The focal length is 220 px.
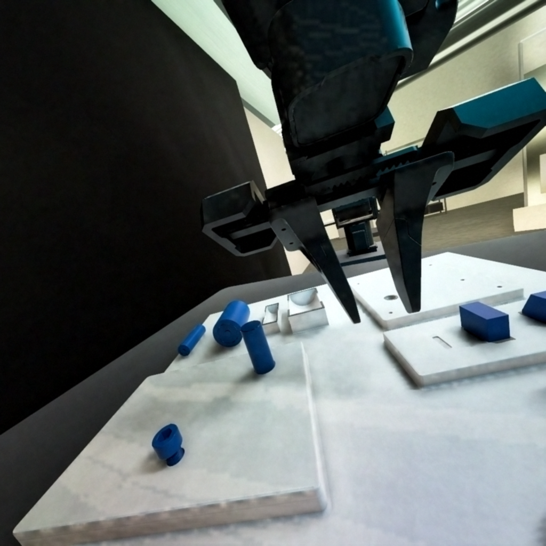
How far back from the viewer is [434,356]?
13.4cm

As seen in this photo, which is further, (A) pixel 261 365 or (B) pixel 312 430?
(A) pixel 261 365

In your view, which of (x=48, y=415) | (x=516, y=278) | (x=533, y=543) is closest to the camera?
(x=533, y=543)

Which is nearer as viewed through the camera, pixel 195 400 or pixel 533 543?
pixel 533 543

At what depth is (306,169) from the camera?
134 mm

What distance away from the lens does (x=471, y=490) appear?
0.081 metres

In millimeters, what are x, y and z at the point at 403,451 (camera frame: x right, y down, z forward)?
(60, 81, 99)

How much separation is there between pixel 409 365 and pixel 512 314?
0.085 m

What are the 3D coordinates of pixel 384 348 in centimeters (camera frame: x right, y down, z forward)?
(8.6, 5.8, 16.6)

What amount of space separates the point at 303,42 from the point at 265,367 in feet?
0.564

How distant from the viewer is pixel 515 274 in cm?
21.0

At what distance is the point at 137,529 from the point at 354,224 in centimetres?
50.8

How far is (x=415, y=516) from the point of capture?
7.9 cm

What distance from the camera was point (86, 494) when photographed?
4.31 inches

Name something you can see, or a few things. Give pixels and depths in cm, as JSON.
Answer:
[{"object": "large blue cylinder", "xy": [228, 319], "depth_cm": 23.2}, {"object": "small blue bolt", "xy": [170, 445], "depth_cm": 10.7}, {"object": "thin blue rod", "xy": [200, 329], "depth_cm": 28.3}]

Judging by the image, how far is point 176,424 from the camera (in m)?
0.136

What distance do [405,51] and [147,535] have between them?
0.218 metres

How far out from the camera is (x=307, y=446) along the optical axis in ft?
0.328
